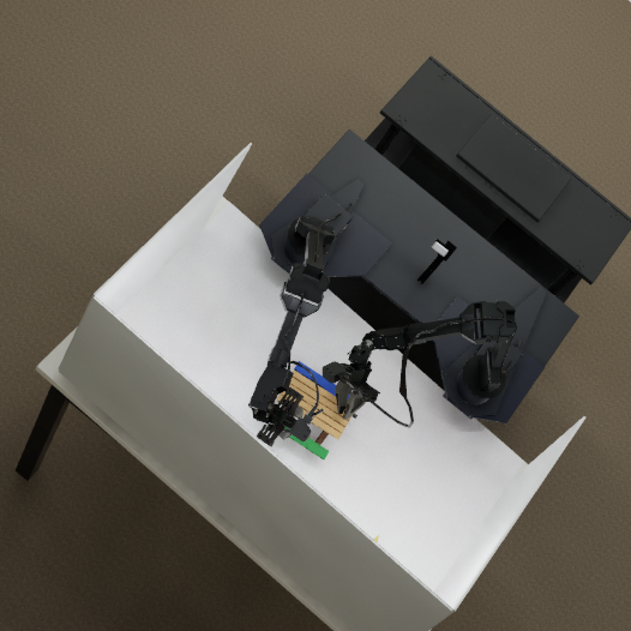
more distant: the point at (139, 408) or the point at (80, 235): the point at (80, 235)
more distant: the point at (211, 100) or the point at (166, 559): the point at (211, 100)
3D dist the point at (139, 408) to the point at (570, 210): 1.59 meters
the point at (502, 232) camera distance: 4.60 meters
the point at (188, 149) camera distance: 4.92 meters
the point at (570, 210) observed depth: 4.38 meters
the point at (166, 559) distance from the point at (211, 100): 1.65 meters
